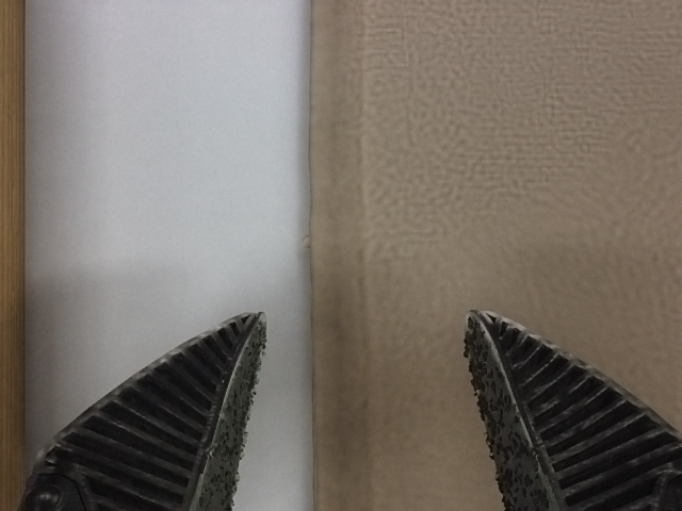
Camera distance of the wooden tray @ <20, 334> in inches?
approx. 7.2 inches
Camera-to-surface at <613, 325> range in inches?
approx. 7.4 inches
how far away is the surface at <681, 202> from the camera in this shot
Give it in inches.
approx. 7.7 inches
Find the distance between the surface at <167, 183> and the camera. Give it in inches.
approx. 7.6 inches
